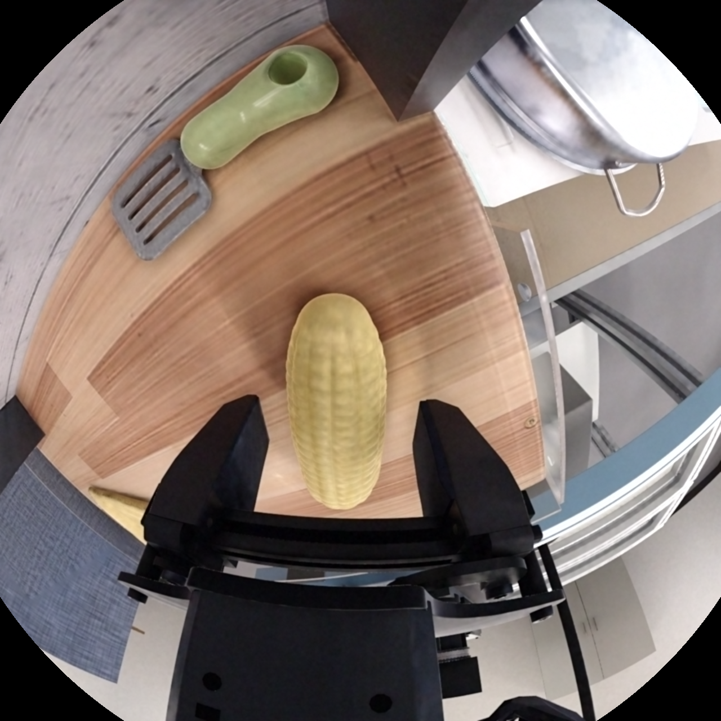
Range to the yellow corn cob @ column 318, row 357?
about 76 mm
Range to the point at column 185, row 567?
about 50 mm
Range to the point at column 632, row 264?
about 565 mm
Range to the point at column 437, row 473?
about 64 mm
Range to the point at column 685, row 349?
about 701 mm
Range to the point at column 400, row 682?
about 15 mm
